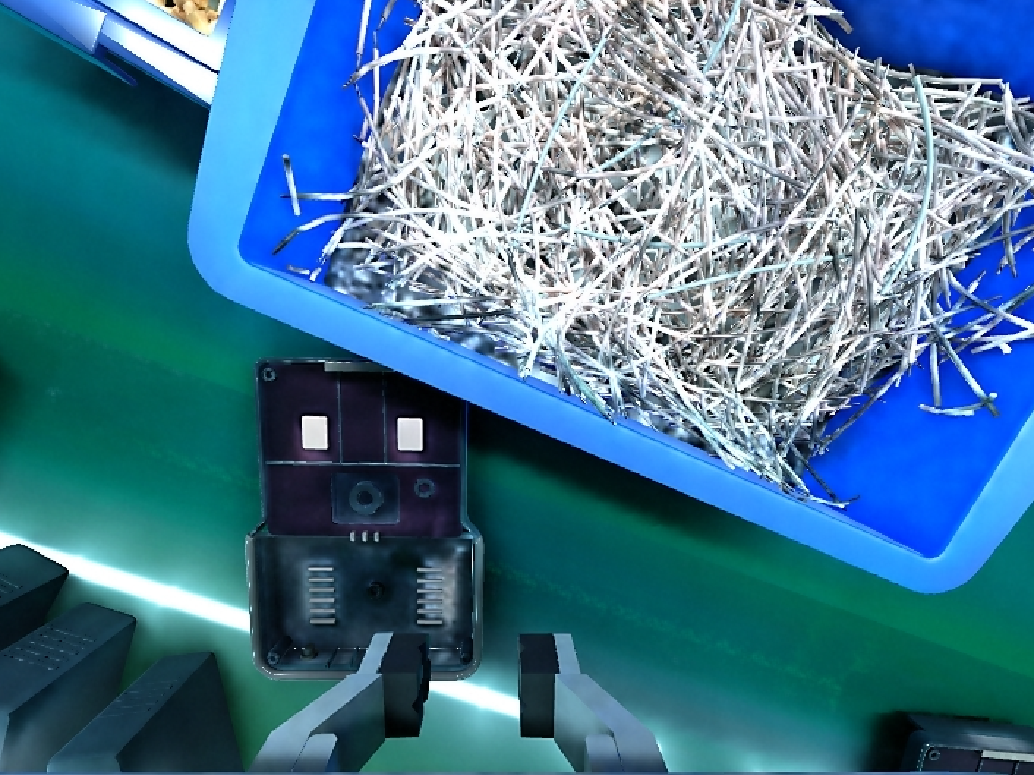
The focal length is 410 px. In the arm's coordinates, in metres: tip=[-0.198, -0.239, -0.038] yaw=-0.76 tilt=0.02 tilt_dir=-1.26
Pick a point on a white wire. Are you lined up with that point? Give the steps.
White wire: at (927, 134)
Spot straight below the gripper: (481, 556)
Gap right in the picture ≈ 0.144 m
Gap up in the picture ≈ 0.153 m
Picture right, in the arm's axes = (cos(yaw), sin(yaw)) = (cos(-0.76), sin(-0.76)) = (0.725, -0.689)
Picture up, in the arm's axes = (-sin(yaw), cos(yaw)) = (0.689, 0.725)
Move = gap right × picture right + gap up × picture up = 0.144 × (0.725, -0.689) + 0.153 × (0.689, 0.725) = (0.210, 0.012) m
Goal = tip + move = (-0.198, -0.239) + (0.210, 0.012) = (0.012, -0.227) m
Length of the move = √(0.210² + 0.012²) = 0.210 m
Lined up (within 0.02 m)? 0.210 ≥ 0.02, so no
